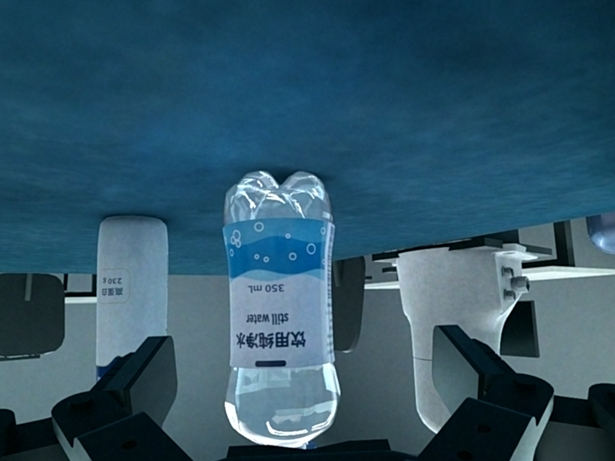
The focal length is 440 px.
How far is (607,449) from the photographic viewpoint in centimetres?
9.1

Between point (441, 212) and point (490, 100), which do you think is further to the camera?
point (441, 212)

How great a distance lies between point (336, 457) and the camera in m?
0.08

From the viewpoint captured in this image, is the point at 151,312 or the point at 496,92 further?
the point at 151,312

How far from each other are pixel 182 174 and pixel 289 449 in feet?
0.59

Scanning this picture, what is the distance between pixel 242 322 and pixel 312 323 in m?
0.04

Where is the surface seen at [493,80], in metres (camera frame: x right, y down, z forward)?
(0.061, -0.049, 0.147)

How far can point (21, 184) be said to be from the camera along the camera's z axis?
24.4 cm

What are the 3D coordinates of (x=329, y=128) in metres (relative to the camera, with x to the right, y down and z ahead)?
(0.009, -0.041, 0.182)

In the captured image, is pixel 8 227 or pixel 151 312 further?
pixel 8 227

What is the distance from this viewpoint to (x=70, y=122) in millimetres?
169

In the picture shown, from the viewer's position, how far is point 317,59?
132mm

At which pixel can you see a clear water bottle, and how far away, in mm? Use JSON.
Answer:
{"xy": [278, 246], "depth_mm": 219}

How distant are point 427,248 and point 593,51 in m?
0.45

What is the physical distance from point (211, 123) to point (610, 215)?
52.1cm

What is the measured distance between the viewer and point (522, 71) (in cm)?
14.2

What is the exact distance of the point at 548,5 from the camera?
112mm

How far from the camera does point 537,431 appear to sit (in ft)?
0.28
